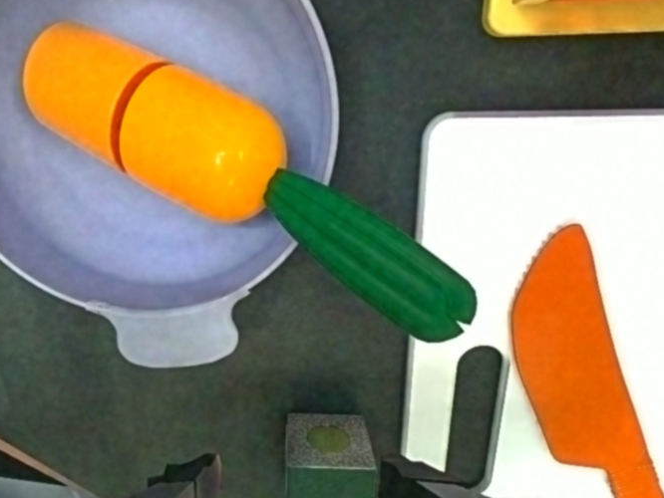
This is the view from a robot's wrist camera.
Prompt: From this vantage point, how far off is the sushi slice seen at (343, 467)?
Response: About 0.190 meters.

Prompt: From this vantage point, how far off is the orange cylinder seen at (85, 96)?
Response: About 0.130 meters.

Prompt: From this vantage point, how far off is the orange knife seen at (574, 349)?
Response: About 0.215 meters.

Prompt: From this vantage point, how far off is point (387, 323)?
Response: About 0.214 meters.

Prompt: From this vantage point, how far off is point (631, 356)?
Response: About 0.223 meters.

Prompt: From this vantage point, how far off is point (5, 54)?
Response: About 0.151 meters.

